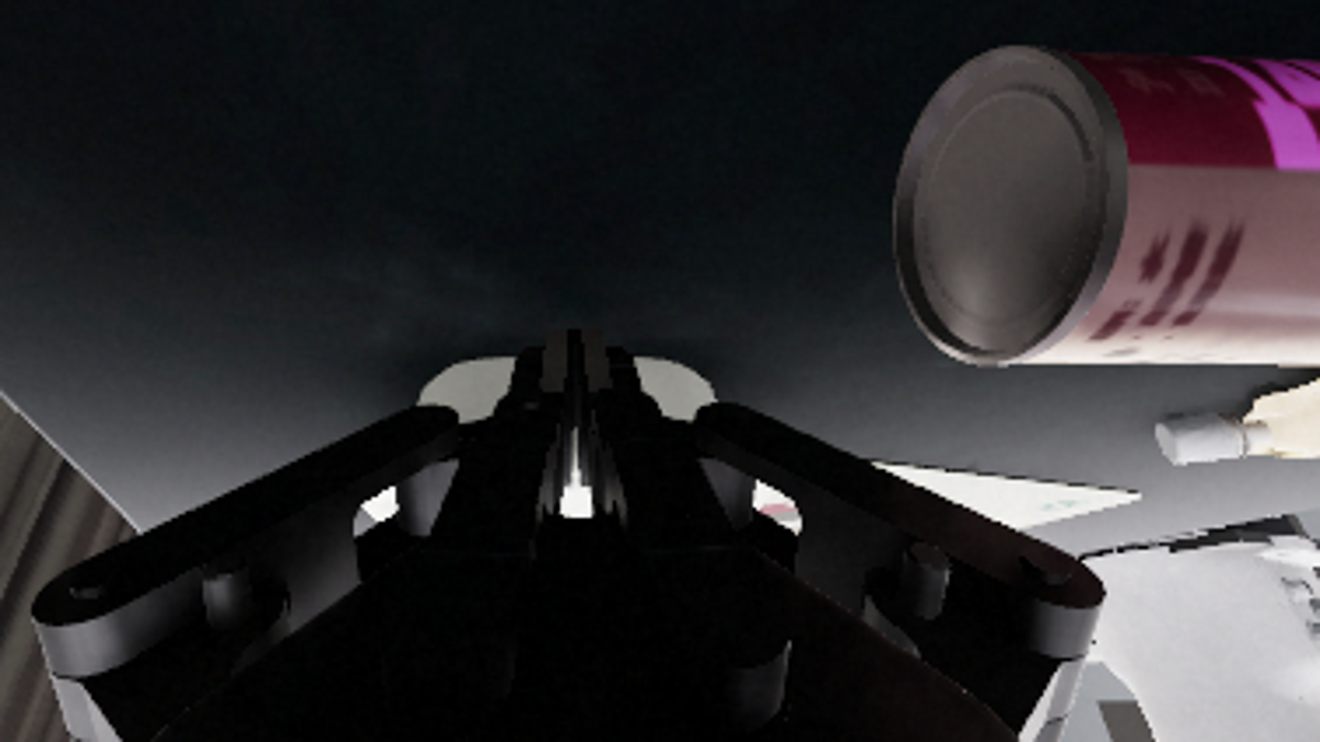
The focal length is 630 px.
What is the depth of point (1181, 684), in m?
0.478
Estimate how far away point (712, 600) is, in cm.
6.2
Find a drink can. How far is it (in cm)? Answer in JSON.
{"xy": [1262, 180], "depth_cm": 8.2}
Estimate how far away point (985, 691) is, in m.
0.069
